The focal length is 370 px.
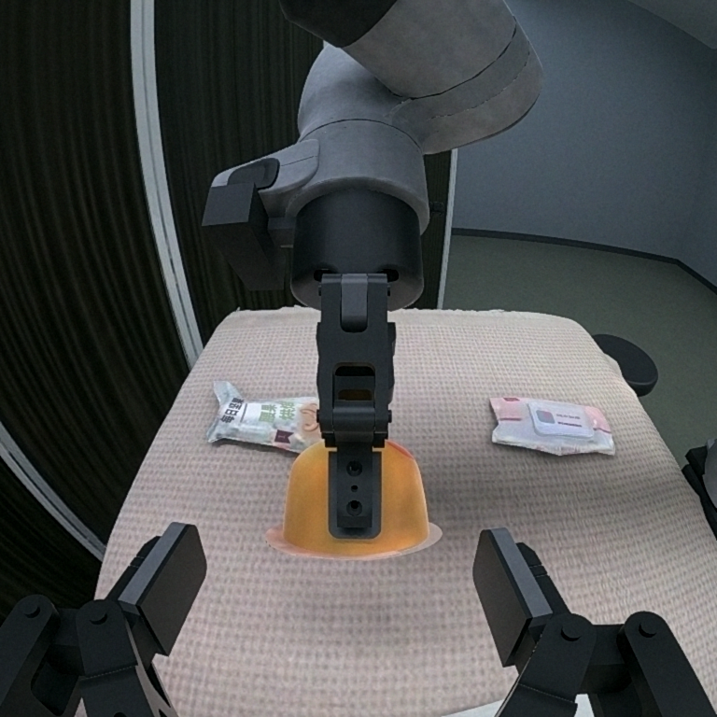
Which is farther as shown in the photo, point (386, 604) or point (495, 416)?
point (495, 416)

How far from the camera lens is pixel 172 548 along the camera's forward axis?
81 millimetres

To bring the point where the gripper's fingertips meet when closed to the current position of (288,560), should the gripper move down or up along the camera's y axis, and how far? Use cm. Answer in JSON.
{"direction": "down", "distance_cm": 13.3}

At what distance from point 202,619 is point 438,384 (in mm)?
416

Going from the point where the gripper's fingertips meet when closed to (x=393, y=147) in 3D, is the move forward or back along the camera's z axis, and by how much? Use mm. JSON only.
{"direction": "forward", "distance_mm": 77}

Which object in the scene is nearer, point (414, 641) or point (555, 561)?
point (414, 641)

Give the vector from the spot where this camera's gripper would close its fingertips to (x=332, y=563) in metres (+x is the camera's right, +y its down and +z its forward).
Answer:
(-0.017, 0.133, 0.202)

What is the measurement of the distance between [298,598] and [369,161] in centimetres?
33.7

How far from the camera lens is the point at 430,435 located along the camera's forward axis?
438 mm

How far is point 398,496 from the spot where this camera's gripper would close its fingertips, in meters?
0.056

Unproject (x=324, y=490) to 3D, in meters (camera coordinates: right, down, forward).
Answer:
(-0.015, 0.057, 0.152)

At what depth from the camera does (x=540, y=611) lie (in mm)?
61

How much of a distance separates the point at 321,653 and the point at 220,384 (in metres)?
0.359

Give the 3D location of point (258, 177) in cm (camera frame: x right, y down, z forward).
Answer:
(-5.7, -10.2, 18.5)

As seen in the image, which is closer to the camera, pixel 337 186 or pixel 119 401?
pixel 337 186

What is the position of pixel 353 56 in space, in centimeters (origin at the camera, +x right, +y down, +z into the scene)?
(-0.3, -16.6, 15.4)

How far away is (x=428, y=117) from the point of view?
0.618 feet

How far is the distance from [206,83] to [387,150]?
746mm

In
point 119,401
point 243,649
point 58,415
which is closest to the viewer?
point 243,649

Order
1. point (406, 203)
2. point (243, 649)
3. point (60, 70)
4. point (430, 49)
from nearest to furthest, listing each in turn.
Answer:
point (430, 49)
point (406, 203)
point (243, 649)
point (60, 70)

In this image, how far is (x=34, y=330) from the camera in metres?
0.535

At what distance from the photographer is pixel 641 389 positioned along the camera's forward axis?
779 mm

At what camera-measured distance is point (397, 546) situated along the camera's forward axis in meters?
0.146

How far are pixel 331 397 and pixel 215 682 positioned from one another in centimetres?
28.6

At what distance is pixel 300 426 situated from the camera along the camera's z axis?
40.6cm

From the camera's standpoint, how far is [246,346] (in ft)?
1.945

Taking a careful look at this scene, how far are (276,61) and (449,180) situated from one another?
0.810 metres
